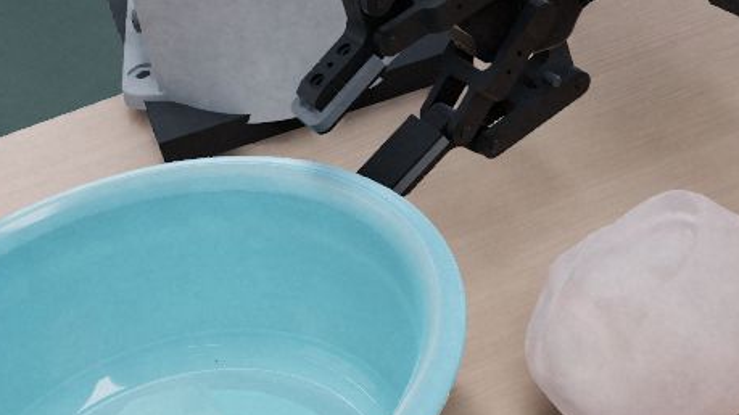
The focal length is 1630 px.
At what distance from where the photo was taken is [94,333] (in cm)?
70.7

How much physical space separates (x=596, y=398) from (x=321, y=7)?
0.31 meters

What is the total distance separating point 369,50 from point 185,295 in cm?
14.7

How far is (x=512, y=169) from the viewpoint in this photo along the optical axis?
79.8 centimetres

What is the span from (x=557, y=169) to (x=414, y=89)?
111 millimetres

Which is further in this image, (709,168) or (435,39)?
(435,39)

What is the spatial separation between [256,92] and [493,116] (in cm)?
17.6

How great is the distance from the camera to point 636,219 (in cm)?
60.7

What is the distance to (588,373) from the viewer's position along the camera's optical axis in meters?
0.59

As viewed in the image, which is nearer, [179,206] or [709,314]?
[709,314]

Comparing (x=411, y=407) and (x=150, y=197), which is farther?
(x=150, y=197)

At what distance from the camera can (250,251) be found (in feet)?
2.28

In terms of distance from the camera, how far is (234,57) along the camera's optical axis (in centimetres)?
83.6

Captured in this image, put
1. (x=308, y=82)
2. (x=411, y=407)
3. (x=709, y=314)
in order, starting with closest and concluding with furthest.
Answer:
(x=411, y=407) < (x=709, y=314) < (x=308, y=82)

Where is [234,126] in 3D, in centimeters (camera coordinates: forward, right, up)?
(84.8, -7.0, 4.2)

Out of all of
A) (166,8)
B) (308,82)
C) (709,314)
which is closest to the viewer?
(709,314)

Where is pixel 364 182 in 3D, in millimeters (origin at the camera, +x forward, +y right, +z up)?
(655, -2, 10)

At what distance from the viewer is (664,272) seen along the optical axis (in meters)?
0.58

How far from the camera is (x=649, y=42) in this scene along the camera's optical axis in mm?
868

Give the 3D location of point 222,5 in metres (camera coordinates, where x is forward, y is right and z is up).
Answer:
(0.823, -0.074, 0.102)

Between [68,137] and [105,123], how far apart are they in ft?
0.07

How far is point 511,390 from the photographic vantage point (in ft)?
2.21

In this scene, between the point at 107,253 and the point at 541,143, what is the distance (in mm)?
234
